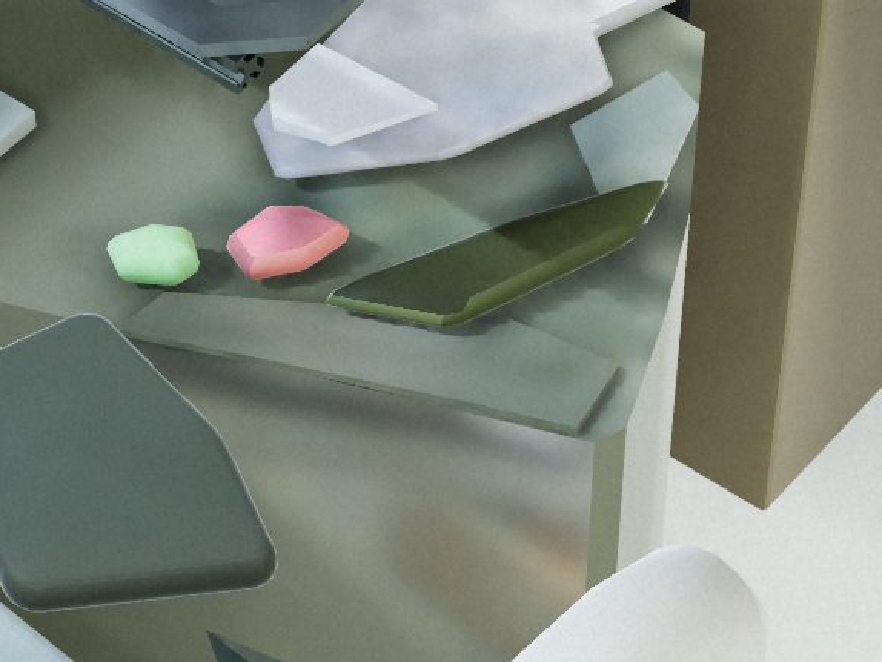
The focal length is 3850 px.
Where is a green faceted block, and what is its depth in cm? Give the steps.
Position in the image: (151, 244)
Opposite edges: (109, 254), (196, 254)
Apparent size = 196 - 109 = 87 px
Actual size ≈ 4.2 cm
Distance = focal length × actual size / apparent size = 3850 × 4.2 / 87 = 185.9 cm
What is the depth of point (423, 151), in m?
1.906
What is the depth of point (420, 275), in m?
1.837
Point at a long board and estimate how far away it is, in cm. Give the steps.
Position in the image: (546, 381)
Opposite edges: (161, 293), (606, 389)
Apparent size = √((606 - 161)² + (389 - 293)²) = 455 px
Actual size ≈ 22.1 cm
Distance = focal length × actual size / apparent size = 3850 × 22.1 / 455 = 187.0 cm
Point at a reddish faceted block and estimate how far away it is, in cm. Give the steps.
Position in the image: (297, 229)
Opposite edges: (241, 268), (322, 214)
Apparent size = √((322 - 241)² + (268 - 214)²) = 97 px
Actual size ≈ 4.8 cm
Distance = focal length × actual size / apparent size = 3850 × 4.8 / 97 = 190.5 cm
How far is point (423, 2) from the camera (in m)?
1.970
